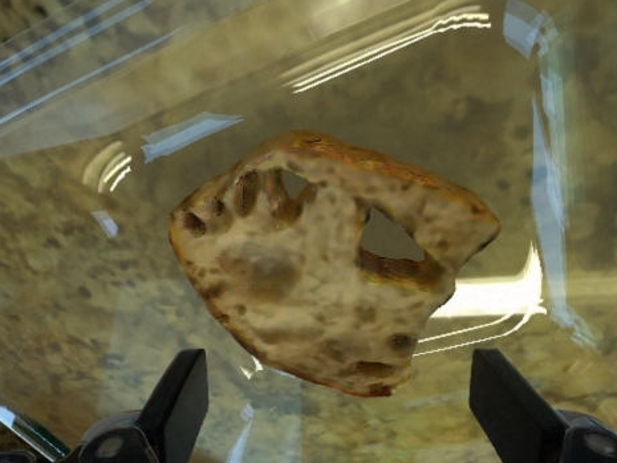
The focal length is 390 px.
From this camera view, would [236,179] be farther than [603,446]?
Yes

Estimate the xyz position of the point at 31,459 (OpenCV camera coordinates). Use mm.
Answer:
(-52, 43, 74)

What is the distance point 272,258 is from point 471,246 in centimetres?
5.9

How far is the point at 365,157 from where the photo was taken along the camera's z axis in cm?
10.1

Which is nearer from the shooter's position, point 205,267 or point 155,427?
point 155,427

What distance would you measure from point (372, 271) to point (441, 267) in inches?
0.79

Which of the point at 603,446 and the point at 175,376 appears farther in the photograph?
the point at 175,376

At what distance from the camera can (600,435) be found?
0.079 metres

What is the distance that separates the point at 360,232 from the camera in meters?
0.113

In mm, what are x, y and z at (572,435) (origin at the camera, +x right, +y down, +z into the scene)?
(54, 41, 79)

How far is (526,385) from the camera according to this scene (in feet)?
0.330

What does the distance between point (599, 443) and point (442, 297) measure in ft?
0.163

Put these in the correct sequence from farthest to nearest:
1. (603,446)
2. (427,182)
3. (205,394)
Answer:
(205,394), (427,182), (603,446)

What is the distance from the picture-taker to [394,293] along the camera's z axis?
11.8cm

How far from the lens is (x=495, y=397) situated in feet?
0.349

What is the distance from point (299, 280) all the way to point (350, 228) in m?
0.025

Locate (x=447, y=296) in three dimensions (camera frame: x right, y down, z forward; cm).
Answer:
(4.2, 2.0, 11.8)

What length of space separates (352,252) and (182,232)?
0.049 metres

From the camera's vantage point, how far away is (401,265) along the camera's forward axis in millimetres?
123

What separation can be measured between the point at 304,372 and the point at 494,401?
6.3 cm

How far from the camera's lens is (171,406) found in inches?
3.63

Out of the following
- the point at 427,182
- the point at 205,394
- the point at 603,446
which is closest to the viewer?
the point at 603,446

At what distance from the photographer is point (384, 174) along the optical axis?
0.324ft
